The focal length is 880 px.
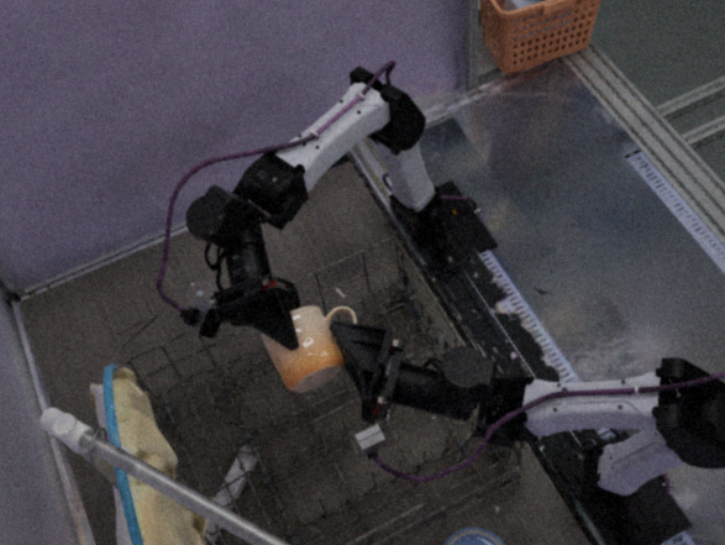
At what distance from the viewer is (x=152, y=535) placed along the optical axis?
1.048 metres

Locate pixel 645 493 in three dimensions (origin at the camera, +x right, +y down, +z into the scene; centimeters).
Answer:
(45.2, 35.3, 137.5)

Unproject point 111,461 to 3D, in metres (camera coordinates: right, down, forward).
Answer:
(-0.262, 0.198, 0.923)

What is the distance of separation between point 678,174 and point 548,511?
74.3 cm

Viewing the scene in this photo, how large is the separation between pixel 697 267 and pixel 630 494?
1.784 ft

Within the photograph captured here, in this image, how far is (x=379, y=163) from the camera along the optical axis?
1811mm

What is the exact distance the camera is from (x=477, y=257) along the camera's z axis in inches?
65.09

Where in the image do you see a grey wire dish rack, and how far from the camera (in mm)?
(162,409), 1514 mm

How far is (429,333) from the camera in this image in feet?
5.020

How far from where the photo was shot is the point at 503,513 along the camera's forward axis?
1388mm

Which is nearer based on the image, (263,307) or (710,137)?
(263,307)

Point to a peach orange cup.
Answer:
(314, 329)

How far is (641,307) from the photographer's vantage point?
1.565 metres

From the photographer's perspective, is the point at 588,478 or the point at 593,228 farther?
the point at 593,228

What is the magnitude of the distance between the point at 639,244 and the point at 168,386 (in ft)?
2.983

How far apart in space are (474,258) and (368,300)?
0.711ft

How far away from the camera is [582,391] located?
107.2cm

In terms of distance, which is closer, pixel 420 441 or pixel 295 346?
pixel 295 346

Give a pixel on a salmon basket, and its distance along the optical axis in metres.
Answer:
(589,5), 1.814 metres

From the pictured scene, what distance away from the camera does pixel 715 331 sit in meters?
1.522
